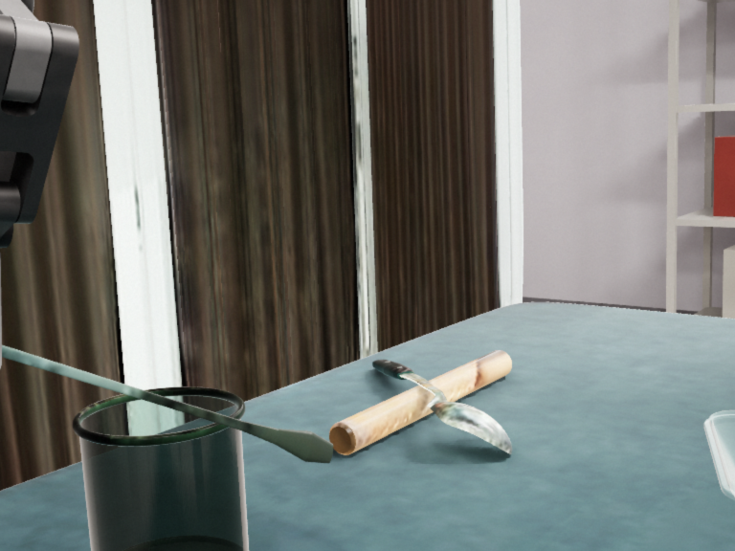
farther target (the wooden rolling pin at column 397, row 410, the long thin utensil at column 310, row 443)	the wooden rolling pin
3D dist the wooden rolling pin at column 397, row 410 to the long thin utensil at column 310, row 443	370 millimetres
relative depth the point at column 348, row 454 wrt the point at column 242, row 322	-454 millimetres
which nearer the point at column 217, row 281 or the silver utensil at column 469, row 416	the silver utensil at column 469, row 416
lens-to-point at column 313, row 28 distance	1082 millimetres
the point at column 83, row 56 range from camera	1085 millimetres
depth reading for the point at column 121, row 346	1153 millimetres
